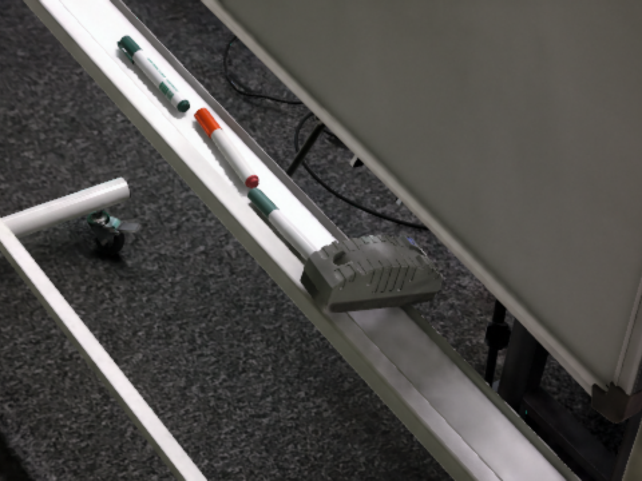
Operator: Which is farther from the spot the photo was taken from, the surface at (0, 417) or the grey whiteboard eraser seen at (345, 287)? Tell me briefly.
Robot: The more distant is the surface at (0, 417).
Operator: Which is farther from the spot the photo was taken from, the surface at (277, 338) or the surface at (304, 34)? Tell me briefly.
Robot: The more distant is the surface at (277, 338).
Operator: Which is farther from the spot the photo was taken from, the surface at (563, 360) or the surface at (250, 477)? Tell me briefly.
Robot: The more distant is the surface at (250, 477).
Operator: Find the distance between the surface at (440, 322) and the camera. Tell me briefly.
Robot: 2.86m.
Operator: Between the surface at (563, 360) and the grey whiteboard eraser seen at (345, 287), how far is it? Tell me briefly.
Robot: 0.33m or so.
Operator: How much distance lies between the surface at (0, 417) and the surface at (277, 338), point to point? Tell me briefly.
Robot: Around 0.44m.
